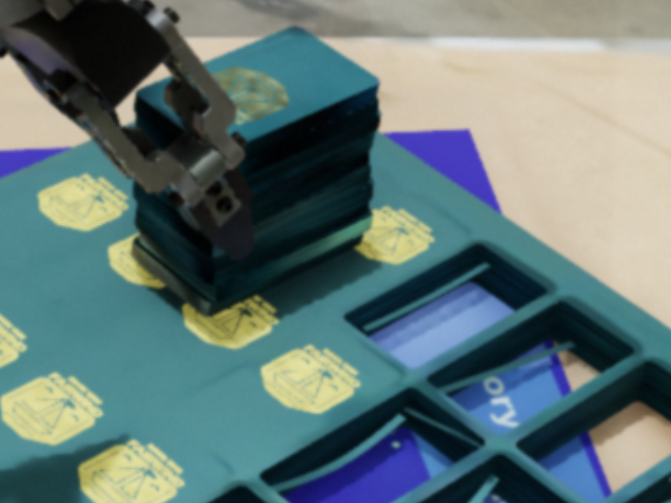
What is the true 3D distance from the point at (x=498, y=356) to the point at (x=308, y=343)?
[A] 0.02 meters
[B] 0.04 meters
[C] 0.08 meters
[D] 0.18 meters
Answer: [C] 0.08 meters
Which lies at the greater depth: the point at (x=179, y=410) or the point at (x=422, y=129)?
[A] the point at (x=422, y=129)
[B] the point at (x=179, y=410)
Answer: [A] the point at (x=422, y=129)
How far back from the lens is the point at (x=498, y=356)?
[A] 0.87 meters
[B] 1.62 meters
[C] 0.46 meters
Answer: [A] 0.87 meters
How far is it from the point at (x=643, y=427) over to the point at (x=258, y=125)?
[A] 0.09 meters
[B] 0.30 meters
[C] 0.20 meters
[D] 0.13 meters
Answer: [C] 0.20 meters
the depth at the point at (x=258, y=125)?
[A] 0.81 meters
[B] 2.46 meters
[C] 4.29 meters
[D] 1.41 meters
Answer: [A] 0.81 meters
